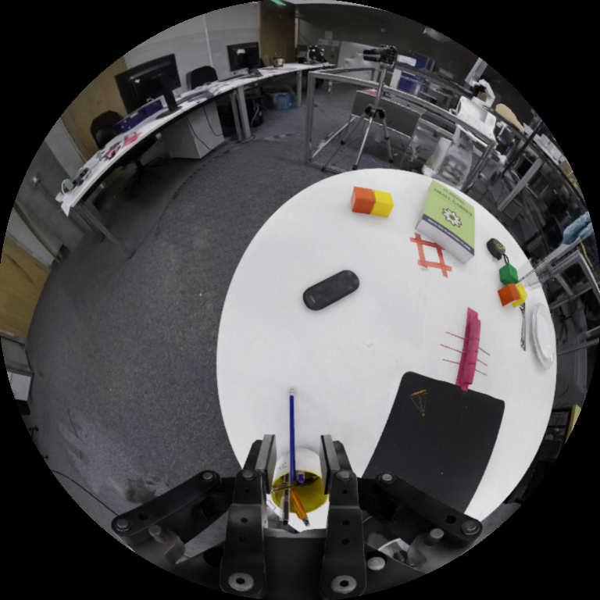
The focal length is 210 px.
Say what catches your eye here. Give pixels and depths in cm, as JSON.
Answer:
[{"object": "red cube", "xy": [361, 198], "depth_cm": 44.1}, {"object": "green book", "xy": [448, 223], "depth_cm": 44.0}, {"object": "pink holder", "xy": [473, 326], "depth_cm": 36.0}, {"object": "blue pencil", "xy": [293, 458], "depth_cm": 21.9}, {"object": "black rounded slab", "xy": [331, 294], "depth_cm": 39.6}]

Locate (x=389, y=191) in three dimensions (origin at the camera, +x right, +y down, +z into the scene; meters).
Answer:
(0.270, -0.326, 0.530)

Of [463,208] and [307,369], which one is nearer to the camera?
[307,369]

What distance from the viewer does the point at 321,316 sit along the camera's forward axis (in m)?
0.39

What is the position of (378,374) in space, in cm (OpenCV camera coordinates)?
(14.5, 13.8, 35.0)

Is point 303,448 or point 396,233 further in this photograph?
point 396,233

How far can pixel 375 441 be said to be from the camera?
30.4 centimetres

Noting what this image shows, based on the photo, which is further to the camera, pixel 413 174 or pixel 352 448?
pixel 413 174

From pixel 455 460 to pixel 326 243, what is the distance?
23.12 inches

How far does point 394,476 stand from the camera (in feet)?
0.20

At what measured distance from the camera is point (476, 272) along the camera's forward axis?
0.44m

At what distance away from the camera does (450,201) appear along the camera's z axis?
47.7 centimetres

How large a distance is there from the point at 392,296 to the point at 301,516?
425 millimetres

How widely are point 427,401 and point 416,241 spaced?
0.38 m

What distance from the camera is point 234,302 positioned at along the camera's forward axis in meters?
0.40

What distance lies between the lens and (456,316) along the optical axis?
1.287ft

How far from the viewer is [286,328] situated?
37.9 cm

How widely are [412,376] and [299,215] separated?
438 mm
